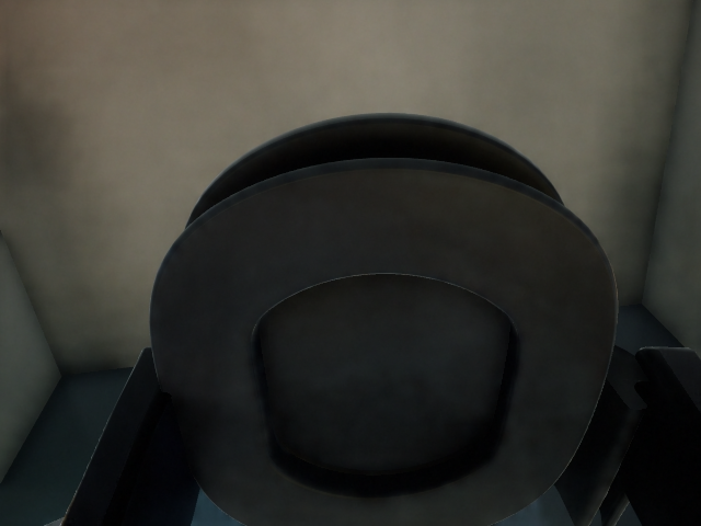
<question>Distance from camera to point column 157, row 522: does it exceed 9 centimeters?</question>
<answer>No</answer>
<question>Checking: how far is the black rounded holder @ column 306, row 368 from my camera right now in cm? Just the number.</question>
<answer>7.3</answer>
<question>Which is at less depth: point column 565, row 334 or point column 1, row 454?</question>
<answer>point column 565, row 334</answer>
